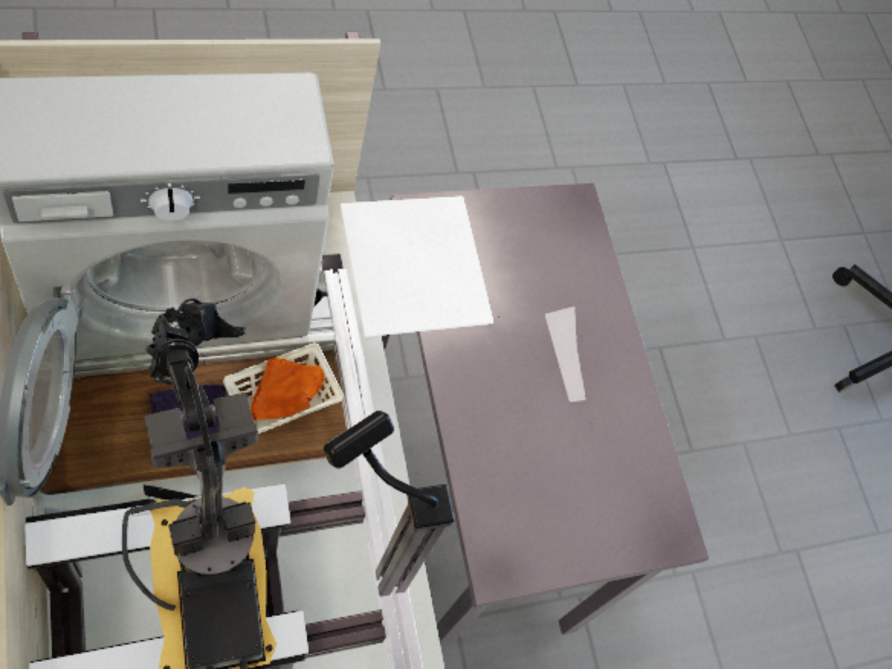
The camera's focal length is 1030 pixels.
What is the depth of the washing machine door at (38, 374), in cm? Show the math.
Actual size ≈ 24.2 cm
Endpoints: (23, 497), (48, 297)
Size in the image = √((48 − 23)² + (497 − 297)²) = 202 px
Distance = focal length × actual size / size in the image = 1030 × 24.2 / 202 = 123.4 cm
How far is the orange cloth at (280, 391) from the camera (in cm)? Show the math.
Actual size ≈ 8.2 cm
Endpoints: (258, 387), (313, 398)
Size in the image = √((313 − 258)² + (398 − 387)²) = 56 px
Distance = focal length × actual size / size in the image = 1030 × 8.2 / 56 = 150.8 cm
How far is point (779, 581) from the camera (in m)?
2.62
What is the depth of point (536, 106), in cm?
315.0
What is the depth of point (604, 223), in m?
2.08
